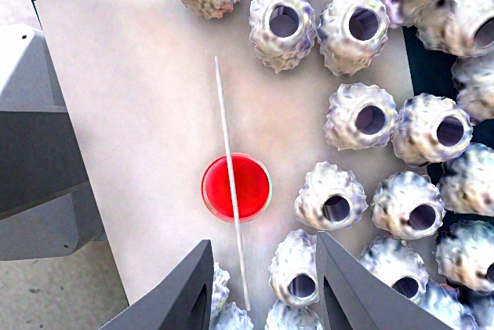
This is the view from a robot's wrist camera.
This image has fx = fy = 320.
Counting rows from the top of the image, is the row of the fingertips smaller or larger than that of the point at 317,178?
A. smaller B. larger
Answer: B. larger
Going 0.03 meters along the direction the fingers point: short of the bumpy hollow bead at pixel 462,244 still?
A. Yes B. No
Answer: A. Yes
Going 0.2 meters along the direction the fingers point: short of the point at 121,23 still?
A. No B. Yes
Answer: A. No
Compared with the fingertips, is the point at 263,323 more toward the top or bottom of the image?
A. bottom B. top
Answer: A. bottom
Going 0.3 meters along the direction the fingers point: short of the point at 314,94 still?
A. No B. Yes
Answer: A. No
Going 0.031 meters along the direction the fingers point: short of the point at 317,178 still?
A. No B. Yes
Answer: B. Yes
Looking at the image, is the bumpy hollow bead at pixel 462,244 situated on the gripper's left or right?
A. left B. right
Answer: B. right
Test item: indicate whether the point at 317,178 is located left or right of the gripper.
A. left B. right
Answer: B. right
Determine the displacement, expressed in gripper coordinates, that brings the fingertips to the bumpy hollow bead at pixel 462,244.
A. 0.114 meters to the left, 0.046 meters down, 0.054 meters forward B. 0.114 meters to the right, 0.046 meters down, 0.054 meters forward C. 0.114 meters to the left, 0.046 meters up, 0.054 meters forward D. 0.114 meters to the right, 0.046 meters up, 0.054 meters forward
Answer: B. 0.114 meters to the right, 0.046 meters down, 0.054 meters forward
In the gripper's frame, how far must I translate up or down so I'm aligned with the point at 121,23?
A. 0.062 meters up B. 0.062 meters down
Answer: A. 0.062 meters up
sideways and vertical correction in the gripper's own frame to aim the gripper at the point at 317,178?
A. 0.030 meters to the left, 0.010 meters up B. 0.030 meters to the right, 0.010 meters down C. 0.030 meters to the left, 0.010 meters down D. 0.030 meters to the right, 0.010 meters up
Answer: B. 0.030 meters to the right, 0.010 meters down
